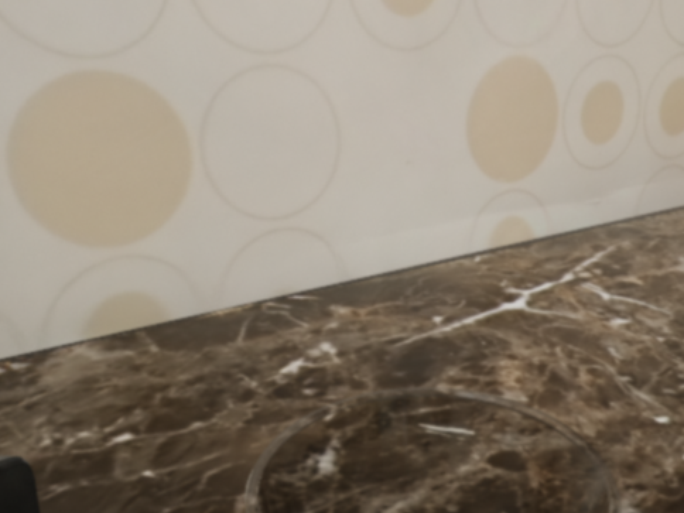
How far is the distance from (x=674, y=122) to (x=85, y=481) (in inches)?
25.78

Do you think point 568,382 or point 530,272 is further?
point 530,272

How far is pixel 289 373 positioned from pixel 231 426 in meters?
0.055

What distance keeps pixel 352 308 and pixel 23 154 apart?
0.693 feet

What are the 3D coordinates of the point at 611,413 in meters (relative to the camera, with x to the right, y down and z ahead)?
(0.130, 0.076, 0.333)

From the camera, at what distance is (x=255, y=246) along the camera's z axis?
20.50 inches

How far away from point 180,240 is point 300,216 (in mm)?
89

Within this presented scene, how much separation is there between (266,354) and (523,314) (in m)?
0.165

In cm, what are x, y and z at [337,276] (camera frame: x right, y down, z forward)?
(-0.3, 1.6, 56.2)

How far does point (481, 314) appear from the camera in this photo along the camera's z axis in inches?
17.76

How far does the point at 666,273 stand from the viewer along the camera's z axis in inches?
20.25

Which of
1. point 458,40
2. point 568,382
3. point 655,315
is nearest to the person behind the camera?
point 568,382

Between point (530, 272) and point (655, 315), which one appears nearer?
point (655, 315)

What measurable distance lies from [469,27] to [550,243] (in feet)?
0.608

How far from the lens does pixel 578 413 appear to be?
13.15 inches

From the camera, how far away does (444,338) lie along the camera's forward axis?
16.49 inches

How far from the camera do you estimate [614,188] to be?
70.0 centimetres

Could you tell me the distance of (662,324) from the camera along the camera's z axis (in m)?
0.429

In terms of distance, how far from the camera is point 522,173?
633 mm

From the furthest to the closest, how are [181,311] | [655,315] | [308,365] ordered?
1. [181,311]
2. [655,315]
3. [308,365]

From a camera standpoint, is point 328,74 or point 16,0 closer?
point 16,0

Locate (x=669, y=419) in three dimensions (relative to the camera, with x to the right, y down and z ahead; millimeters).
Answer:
(156, 78, 326)

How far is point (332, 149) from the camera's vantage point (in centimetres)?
53.3
